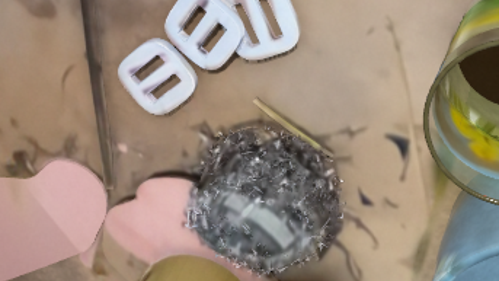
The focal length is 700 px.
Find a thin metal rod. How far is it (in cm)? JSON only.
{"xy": [102, 137], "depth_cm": 40.8}
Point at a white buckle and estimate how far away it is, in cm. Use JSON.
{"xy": [210, 24], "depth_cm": 35.5}
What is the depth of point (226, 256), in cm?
42.8
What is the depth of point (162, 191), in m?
0.417
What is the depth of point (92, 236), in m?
0.449
